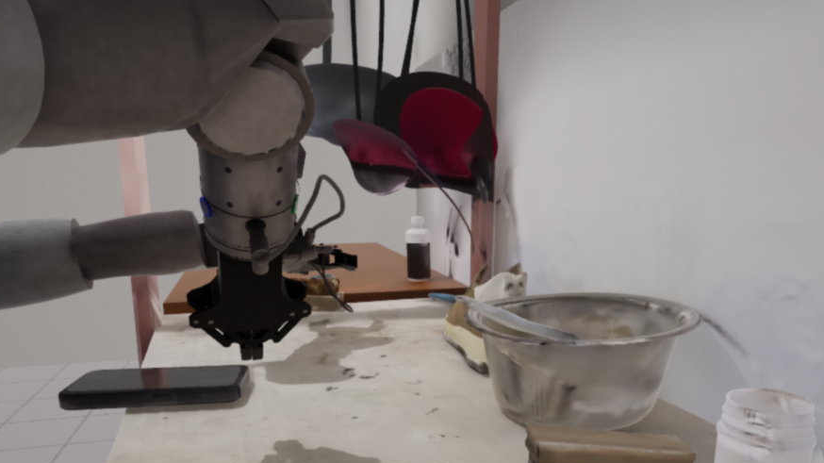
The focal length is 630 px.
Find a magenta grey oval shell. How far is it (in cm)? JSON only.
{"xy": [382, 157], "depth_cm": 97.0}
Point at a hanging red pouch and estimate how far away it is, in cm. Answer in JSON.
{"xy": [437, 140], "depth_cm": 99.7}
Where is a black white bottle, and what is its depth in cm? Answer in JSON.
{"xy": [415, 272], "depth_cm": 129.8}
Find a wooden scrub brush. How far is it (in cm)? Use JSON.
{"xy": [641, 460], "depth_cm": 42.2}
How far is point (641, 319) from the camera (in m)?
0.65
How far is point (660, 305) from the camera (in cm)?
63.1
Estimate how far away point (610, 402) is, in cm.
52.9
